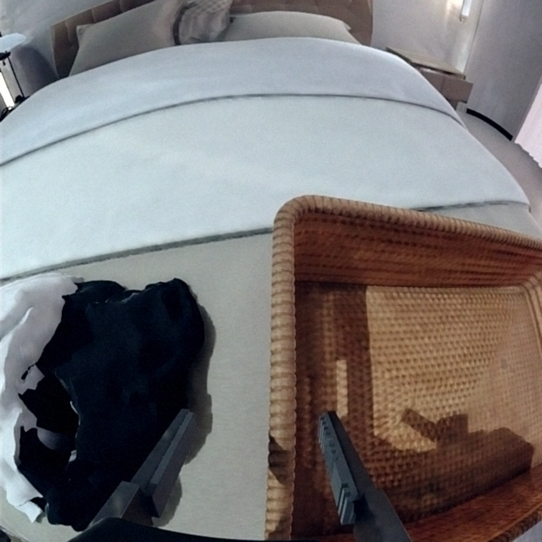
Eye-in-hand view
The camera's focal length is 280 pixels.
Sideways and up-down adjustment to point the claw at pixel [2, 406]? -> Shift it 22.2 cm to the left and 4.7 cm down.
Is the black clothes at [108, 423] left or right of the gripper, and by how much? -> Estimate: 12.2 cm to the left.
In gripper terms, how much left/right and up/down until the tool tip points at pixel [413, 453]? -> Just 14.7 cm to the right and 11.5 cm down.
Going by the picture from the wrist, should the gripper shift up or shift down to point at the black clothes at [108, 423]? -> Should be down.
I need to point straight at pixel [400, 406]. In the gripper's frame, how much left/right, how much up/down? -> To line the gripper up with pixel [400, 406] in its own frame, it should move 13.6 cm to the right and 7.0 cm down.
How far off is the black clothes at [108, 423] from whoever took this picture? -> Close to 17.3 cm.
